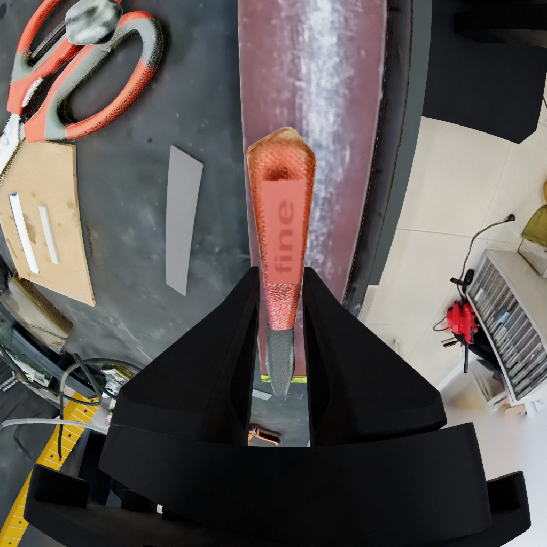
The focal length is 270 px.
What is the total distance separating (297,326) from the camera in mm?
166

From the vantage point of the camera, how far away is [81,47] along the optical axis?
73 mm

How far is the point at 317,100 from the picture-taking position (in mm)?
81

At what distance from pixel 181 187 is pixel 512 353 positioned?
1281mm

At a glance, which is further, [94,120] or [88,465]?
[88,465]

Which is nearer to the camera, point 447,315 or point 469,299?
point 469,299

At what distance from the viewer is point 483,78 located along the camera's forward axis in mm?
380

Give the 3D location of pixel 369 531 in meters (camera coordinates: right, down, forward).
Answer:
(0.015, 0.039, 0.026)

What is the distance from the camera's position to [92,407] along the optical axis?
370 mm

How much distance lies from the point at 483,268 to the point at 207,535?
142.5cm

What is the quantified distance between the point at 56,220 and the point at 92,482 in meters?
0.74

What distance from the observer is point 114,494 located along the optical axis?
43.6cm

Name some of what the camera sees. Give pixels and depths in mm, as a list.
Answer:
- beige-grey rectangular block (32, 309): 207 mm
- orange grey scissors (54, 108): 88 mm
- small drawer rack (489, 297): 976 mm
- flat light-grey strip (181, 226): 150 mm
- red handled file (277, 186): 76 mm
- orange handled small pliers (254, 426): 393 mm

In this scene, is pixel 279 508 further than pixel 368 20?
No

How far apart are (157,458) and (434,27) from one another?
73.2 centimetres

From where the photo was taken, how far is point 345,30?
6.2cm

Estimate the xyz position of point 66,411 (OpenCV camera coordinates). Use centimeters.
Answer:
(-35.2, 23.5, 32.0)

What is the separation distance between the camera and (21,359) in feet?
0.85
